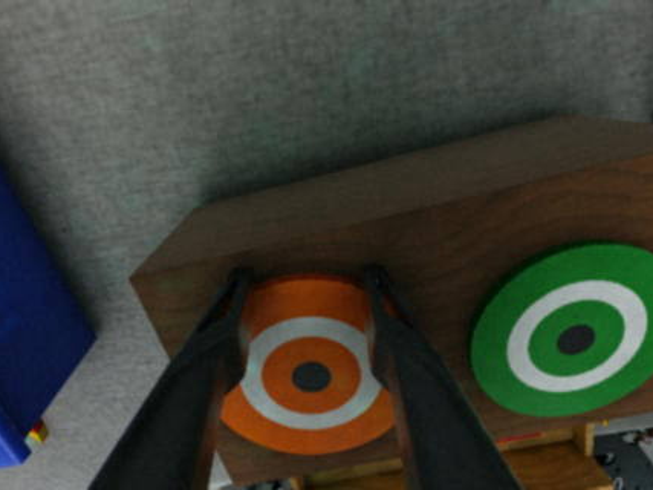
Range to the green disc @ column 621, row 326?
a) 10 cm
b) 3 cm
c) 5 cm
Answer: a
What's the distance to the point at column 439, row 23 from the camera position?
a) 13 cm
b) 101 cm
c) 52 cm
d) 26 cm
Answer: a
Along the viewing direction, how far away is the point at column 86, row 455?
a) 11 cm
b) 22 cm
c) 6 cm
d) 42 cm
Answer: b
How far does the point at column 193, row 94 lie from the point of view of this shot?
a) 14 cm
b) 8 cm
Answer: a
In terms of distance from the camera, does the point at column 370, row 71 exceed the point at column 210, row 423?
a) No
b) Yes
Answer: b
